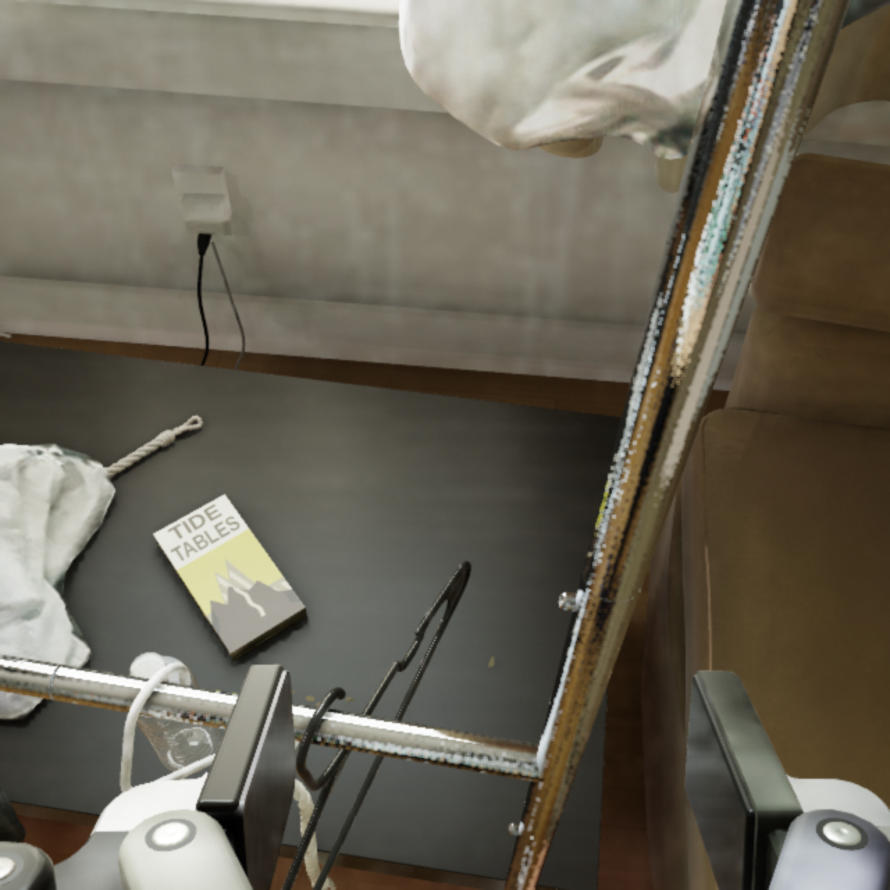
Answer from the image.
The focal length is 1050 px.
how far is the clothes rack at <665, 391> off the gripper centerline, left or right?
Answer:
Right by 59 millimeters
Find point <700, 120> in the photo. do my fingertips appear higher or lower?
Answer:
Lower
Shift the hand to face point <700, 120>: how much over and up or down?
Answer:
Right by 53 millimeters; up by 92 millimeters
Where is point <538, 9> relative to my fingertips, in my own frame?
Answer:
Right by 15 millimeters; up by 118 millimeters; forward by 116 millimeters
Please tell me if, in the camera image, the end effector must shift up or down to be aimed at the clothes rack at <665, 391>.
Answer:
Up
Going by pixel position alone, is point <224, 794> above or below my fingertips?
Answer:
Below
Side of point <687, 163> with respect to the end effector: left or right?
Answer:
Right
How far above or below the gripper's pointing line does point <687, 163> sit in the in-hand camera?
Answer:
Up by 82 millimeters
